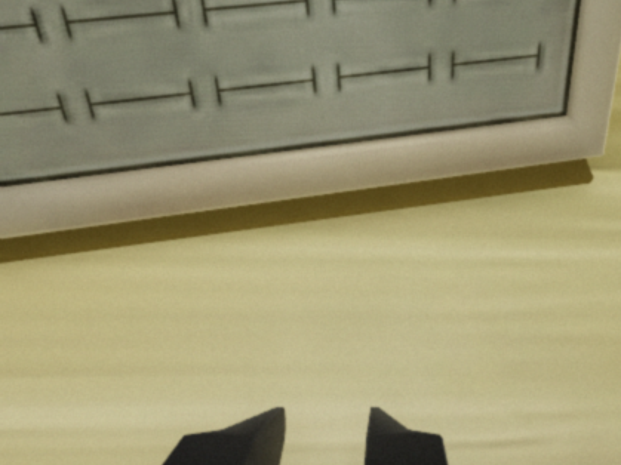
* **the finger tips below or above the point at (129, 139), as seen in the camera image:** below
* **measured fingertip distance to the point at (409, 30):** 4 in
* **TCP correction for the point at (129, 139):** 2 in left, 2 in up
